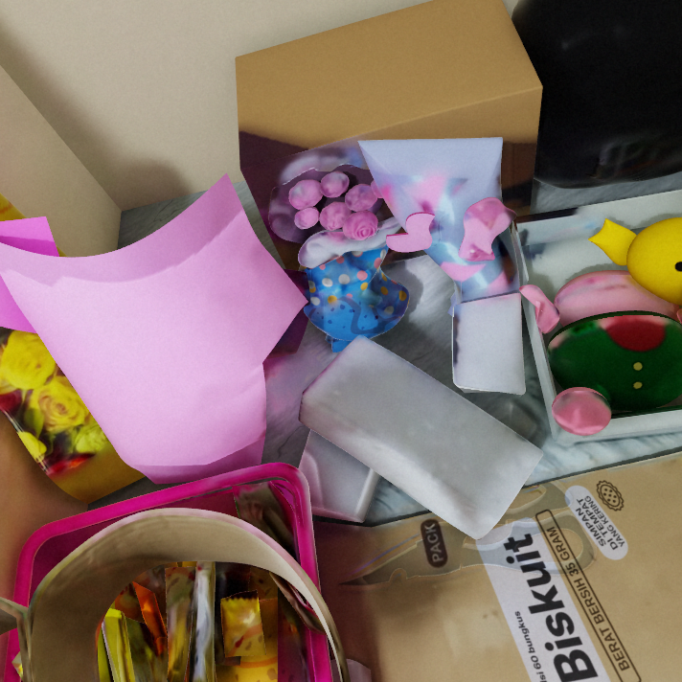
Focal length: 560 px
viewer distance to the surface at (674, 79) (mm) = 430
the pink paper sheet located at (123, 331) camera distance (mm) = 327
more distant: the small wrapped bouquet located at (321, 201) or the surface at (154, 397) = small wrapped bouquet located at (321, 201)
